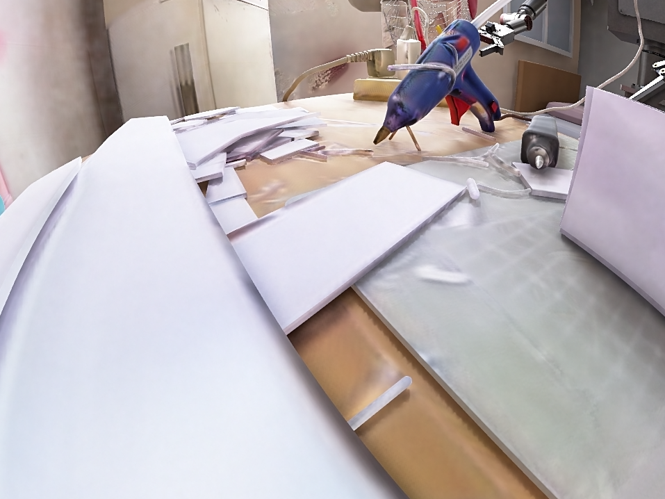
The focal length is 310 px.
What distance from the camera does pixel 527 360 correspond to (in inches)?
2.43

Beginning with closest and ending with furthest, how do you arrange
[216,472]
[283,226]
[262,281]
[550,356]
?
1. [216,472]
2. [550,356]
3. [262,281]
4. [283,226]

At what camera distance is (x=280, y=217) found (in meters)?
0.118

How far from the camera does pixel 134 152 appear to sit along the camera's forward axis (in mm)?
180

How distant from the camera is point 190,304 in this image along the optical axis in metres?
0.070

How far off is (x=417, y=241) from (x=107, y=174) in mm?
160

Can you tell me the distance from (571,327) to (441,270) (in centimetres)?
4.4

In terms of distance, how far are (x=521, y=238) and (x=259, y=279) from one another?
0.095 metres

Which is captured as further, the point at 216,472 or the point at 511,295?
the point at 511,295

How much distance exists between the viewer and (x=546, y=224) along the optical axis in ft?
0.360

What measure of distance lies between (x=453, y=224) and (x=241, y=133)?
170 millimetres

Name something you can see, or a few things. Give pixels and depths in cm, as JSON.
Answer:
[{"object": "blue hot glue gun", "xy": [421, 94], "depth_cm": 17.5}, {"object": "long strip", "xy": [20, 233], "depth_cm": 5.9}]

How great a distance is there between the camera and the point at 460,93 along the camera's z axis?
195 millimetres

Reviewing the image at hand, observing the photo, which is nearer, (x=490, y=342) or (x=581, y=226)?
(x=490, y=342)

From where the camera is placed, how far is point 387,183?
0.450ft

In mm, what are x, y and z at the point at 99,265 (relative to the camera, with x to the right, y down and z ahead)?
(-68, 5, 73)

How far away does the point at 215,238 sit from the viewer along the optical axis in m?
0.098

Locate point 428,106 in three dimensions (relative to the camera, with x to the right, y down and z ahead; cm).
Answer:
(6.2, -9.4, 18.1)
